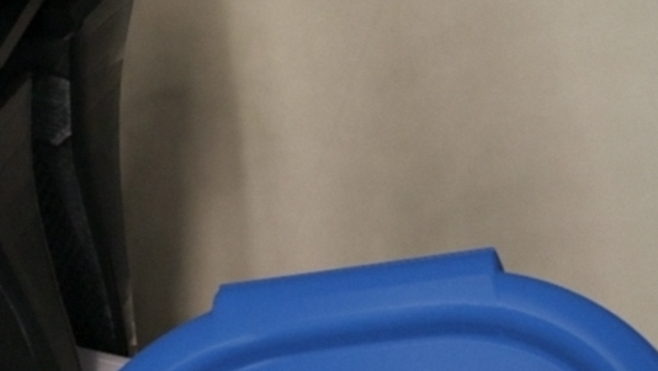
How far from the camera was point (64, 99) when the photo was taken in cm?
60.6

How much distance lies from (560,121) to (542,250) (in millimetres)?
27

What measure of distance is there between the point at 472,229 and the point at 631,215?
0.029 m

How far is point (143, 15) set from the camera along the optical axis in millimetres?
707

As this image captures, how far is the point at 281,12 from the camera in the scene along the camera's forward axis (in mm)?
698

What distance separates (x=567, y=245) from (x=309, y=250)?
0.048m

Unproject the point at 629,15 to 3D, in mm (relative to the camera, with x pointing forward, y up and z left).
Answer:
(675, 31, -55)

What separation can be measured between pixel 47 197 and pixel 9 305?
0.90 inches

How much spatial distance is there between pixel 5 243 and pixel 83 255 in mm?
34

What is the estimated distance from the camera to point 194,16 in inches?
27.70

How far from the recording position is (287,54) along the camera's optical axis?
2.273ft

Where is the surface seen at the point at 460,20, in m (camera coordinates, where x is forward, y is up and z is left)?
(0.685, 0.031, -0.025)

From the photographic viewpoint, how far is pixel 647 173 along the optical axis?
0.657 m

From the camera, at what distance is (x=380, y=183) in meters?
0.672

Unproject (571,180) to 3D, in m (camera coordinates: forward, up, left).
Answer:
(0.661, 0.001, -0.044)

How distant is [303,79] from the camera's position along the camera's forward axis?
689mm

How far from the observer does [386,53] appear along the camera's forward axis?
68.6 cm
